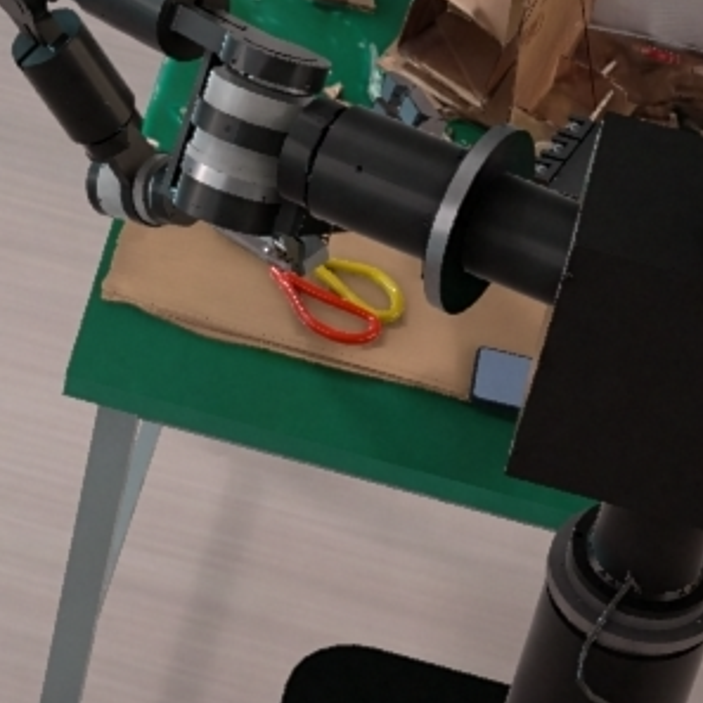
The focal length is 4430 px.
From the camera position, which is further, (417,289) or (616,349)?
(417,289)

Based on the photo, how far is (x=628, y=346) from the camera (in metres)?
3.639

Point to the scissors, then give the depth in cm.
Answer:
[353,308], 442.6 cm

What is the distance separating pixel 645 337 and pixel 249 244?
2.980ft

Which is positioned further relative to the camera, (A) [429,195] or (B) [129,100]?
(B) [129,100]

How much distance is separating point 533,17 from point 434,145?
0.848 meters

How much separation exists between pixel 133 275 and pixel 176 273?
4.4 cm

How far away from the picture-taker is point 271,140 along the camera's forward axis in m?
3.740

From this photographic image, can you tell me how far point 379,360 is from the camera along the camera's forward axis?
4.395m

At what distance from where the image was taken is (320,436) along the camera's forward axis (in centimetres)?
432.0

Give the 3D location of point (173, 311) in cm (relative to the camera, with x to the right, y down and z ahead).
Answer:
(-17.6, -4.0, 439.6)

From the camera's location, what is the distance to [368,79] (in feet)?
15.411

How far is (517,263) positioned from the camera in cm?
365.8

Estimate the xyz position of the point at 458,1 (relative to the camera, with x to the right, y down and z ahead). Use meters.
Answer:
(0.110, -0.363, 4.596)

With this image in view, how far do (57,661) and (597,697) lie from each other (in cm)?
91.0

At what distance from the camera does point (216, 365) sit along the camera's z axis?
171.74 inches

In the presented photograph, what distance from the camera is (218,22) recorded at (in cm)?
380.1
